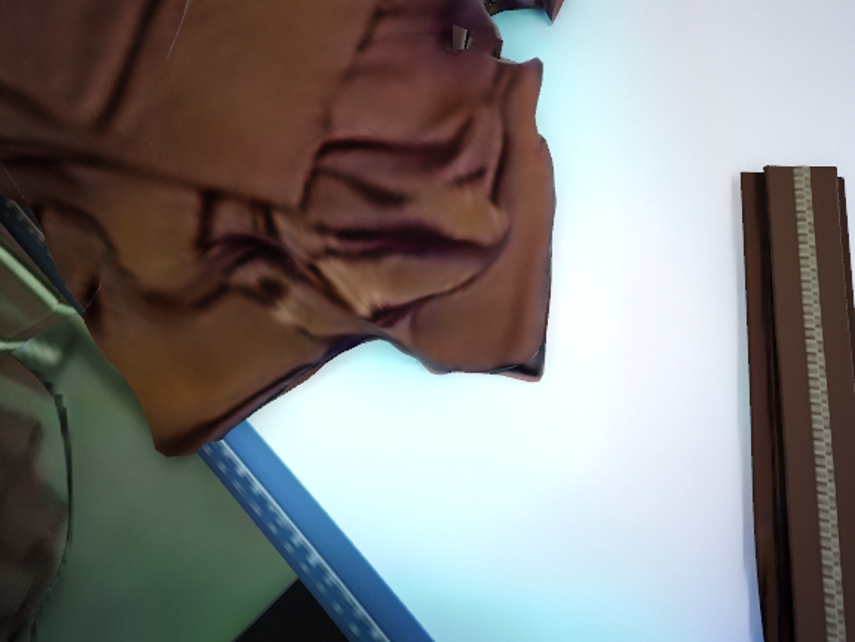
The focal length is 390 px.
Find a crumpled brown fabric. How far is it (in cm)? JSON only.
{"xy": [474, 149], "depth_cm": 13.7}
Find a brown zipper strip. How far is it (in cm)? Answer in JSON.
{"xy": [820, 393], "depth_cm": 13.5}
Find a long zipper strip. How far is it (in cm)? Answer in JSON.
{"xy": [780, 474], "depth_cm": 13.6}
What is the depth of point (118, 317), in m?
0.17
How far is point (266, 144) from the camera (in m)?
0.13
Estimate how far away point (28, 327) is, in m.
0.20
